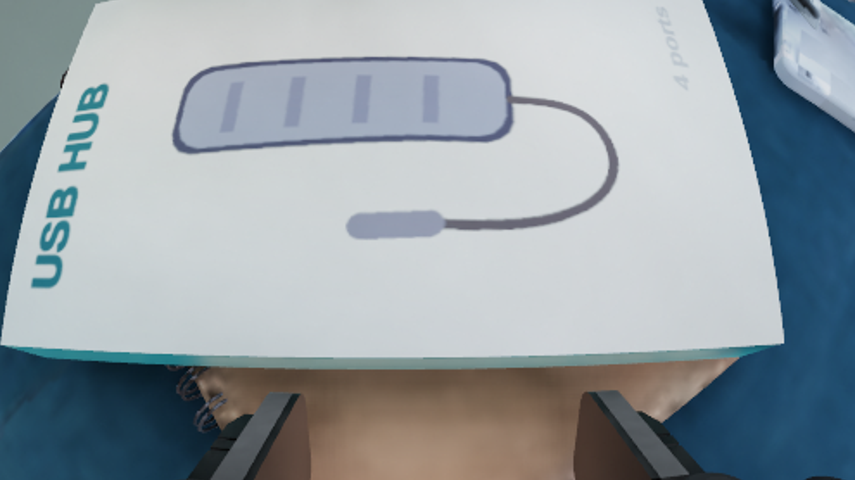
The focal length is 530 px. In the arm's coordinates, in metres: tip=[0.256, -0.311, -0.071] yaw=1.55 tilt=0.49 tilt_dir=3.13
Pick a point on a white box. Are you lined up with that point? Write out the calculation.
White box: at (475, 149)
Going straight down, the gripper lands at: (442, 440)
Gap right in the picture ~ 0.008 m
Gap up in the picture ~ 0.064 m
Picture right, in the arm's axes = (cos(yaw), sin(yaw)) = (cos(1.55), sin(1.55)) = (0.021, 1.000)
Picture up, in the arm's axes = (-sin(yaw), cos(yaw)) = (-1.000, 0.021)
Move = gap right * picture right + gap up * picture up = 0.008 * (0.021, 1.000) + 0.064 * (-1.000, 0.021) = (-0.064, 0.009) m
New position = tip + move = (0.256, -0.311) + (-0.064, 0.009) = (0.192, -0.302) m
Distance to move = sqrt((-0.064)**2 + 0.009**2) = 0.065 m
Lined up (within 0.02 m)? 0.065 >= 0.02, so no
